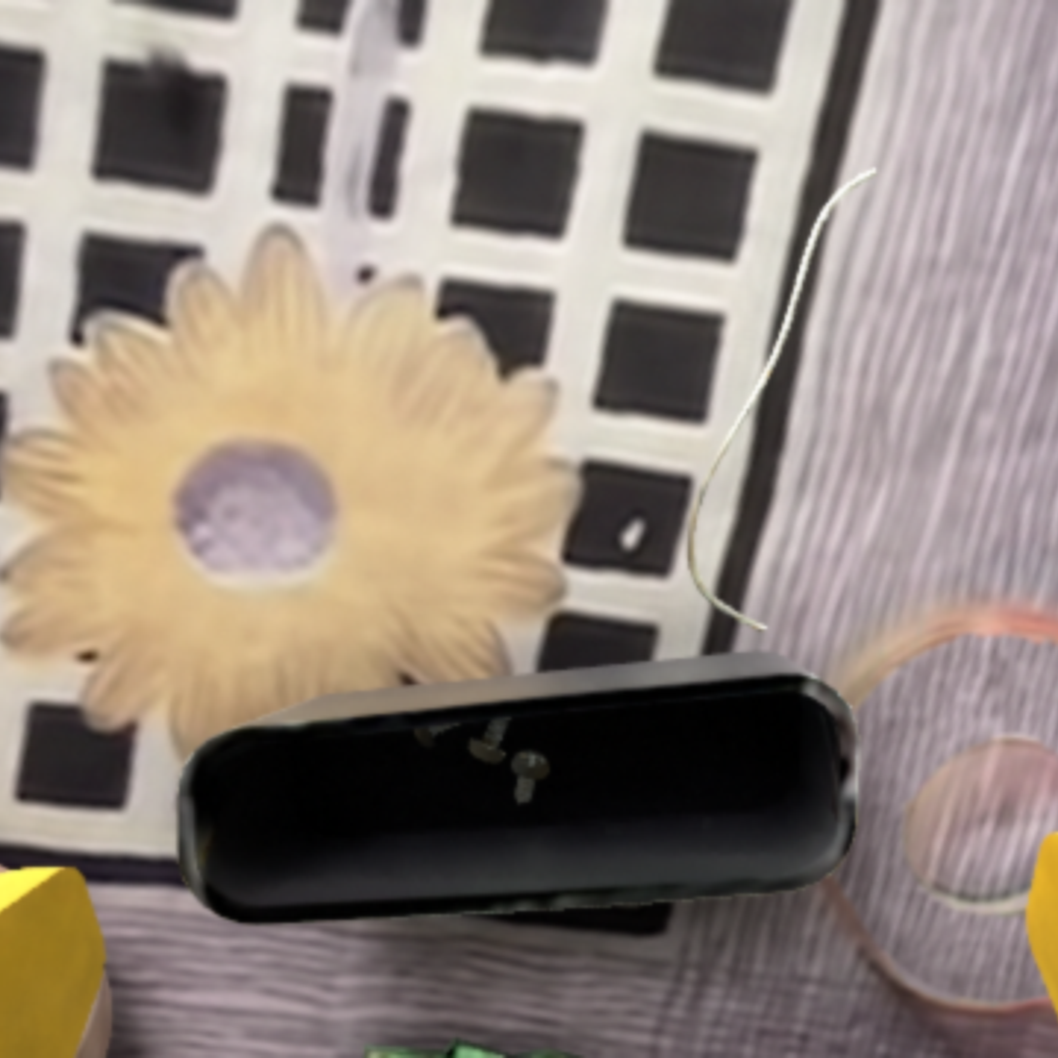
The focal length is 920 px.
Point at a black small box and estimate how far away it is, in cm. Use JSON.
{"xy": [677, 745], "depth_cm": 12.5}
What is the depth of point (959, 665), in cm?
12.8
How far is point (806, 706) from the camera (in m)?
0.119
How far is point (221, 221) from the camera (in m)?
0.116
